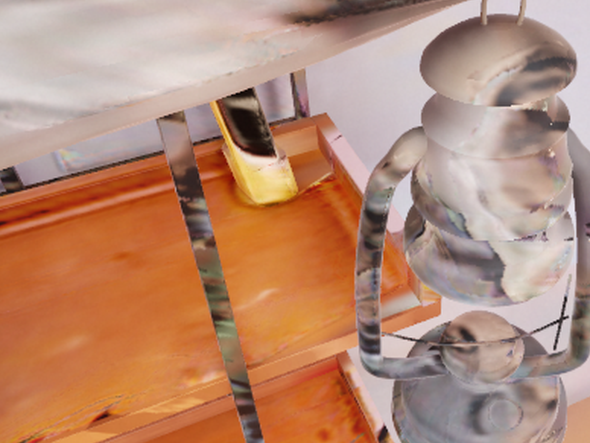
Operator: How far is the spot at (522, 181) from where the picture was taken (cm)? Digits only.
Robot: 31.6
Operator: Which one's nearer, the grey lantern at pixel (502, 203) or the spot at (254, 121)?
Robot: grey lantern at pixel (502, 203)
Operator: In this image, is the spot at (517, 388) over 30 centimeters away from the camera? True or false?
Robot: true
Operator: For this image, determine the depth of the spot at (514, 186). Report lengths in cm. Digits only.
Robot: 31.7
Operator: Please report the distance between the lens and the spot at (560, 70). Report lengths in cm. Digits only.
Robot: 28.7
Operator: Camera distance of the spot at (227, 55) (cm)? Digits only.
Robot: 21.7
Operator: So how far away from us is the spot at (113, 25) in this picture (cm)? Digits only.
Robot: 20.1
